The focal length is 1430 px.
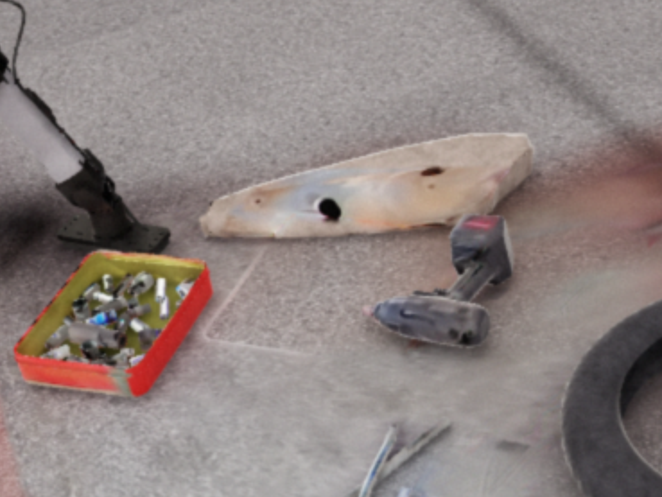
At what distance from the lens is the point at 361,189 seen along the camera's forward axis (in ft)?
7.885

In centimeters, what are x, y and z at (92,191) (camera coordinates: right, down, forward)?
(-39.2, -9.3, 237.6)

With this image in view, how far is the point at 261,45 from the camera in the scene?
3.032 meters

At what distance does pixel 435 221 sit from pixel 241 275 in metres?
0.332

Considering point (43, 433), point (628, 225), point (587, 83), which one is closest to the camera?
point (43, 433)

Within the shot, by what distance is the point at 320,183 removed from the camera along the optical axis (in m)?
2.428

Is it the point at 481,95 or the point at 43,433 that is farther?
the point at 481,95

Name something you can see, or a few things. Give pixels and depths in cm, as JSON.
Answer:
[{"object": "long curved beige panel", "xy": [467, 167], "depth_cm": 238.9}, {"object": "thin silver rod", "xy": [384, 453], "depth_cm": 191.8}, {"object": "red tray", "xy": [169, 340], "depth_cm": 218.2}, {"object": "black cordless impact wrench", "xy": [479, 266], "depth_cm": 218.5}]

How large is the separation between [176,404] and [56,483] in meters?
0.213

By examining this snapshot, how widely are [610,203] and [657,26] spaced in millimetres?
630

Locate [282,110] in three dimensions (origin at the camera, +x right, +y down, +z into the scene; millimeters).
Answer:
(-93, -266, 2790)

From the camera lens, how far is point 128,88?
2962 mm

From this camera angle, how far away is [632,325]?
1.952 metres

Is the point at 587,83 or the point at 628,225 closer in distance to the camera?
the point at 628,225

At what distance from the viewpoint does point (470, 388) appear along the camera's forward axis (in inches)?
80.09

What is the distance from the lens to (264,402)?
2.079 meters

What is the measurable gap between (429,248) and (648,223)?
0.356 m

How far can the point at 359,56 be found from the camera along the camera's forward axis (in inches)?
115.17
